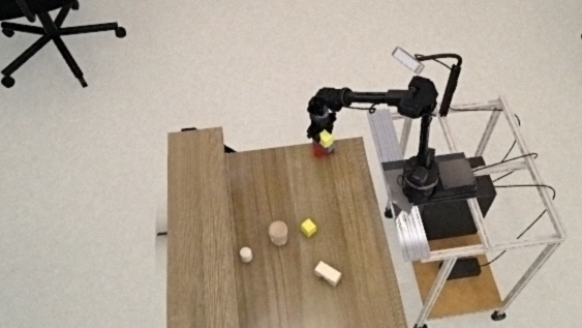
### Tell me the distance from the viewpoint to pixel (204,264). Report lengths in metres. Format: JSON
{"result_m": 1.31}

### Tell me the distance from the viewpoint to pixel (365,221). Report lengths in metres. Format: JSON
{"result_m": 1.50}

### Tell me the distance from the viewpoint to pixel (363,164). Report lengths in metres. Format: JSON
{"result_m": 1.60}

